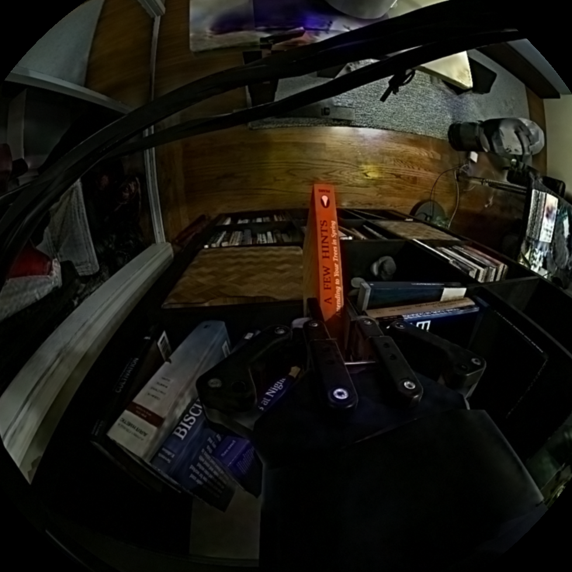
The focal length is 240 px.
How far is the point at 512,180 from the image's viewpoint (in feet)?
3.416

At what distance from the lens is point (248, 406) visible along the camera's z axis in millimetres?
78

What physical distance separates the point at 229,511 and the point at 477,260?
0.999 metres

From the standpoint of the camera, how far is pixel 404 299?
0.369 metres

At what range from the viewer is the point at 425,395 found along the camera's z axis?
0.073 m

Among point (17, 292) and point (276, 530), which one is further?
point (17, 292)

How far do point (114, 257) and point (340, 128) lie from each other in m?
1.692

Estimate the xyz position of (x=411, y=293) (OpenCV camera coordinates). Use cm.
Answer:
(21.1, 1.2, 36.5)

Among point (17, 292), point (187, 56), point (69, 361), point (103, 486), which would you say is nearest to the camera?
point (103, 486)

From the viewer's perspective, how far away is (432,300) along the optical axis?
378 mm

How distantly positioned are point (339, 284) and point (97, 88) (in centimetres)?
113.9

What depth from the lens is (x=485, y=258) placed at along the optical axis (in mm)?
632

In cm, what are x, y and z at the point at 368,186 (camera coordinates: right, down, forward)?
(51.8, -62.2, 134.0)

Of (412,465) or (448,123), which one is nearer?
(412,465)

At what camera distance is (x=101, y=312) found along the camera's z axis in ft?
2.163

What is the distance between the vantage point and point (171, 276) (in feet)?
1.631

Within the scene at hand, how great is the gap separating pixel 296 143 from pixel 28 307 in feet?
4.770
